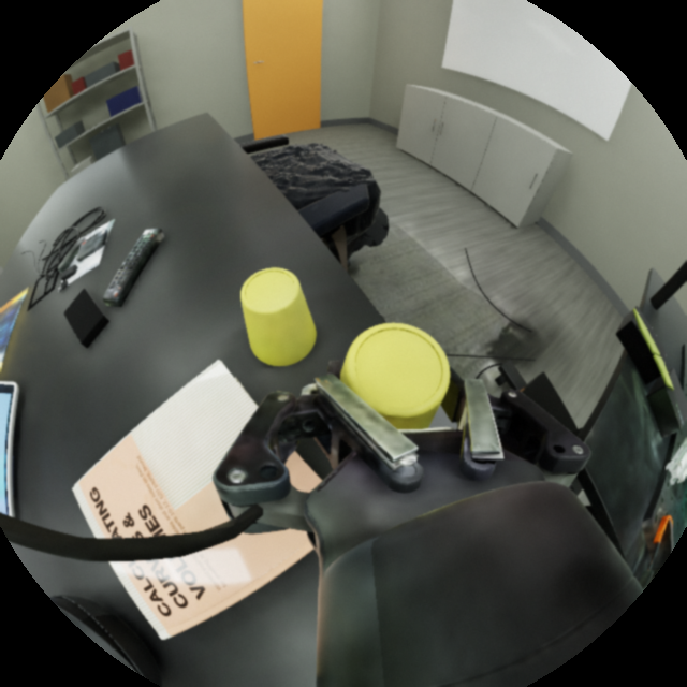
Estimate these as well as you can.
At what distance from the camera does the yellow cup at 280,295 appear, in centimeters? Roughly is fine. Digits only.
23

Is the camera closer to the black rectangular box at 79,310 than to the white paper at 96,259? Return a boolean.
True

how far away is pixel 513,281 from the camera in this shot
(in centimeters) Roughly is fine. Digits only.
141

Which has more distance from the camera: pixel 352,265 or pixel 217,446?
pixel 352,265

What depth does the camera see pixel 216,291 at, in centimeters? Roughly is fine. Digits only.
33

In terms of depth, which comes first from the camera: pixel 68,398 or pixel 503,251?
pixel 68,398

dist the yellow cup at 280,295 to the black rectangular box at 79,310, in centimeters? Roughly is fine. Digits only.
39

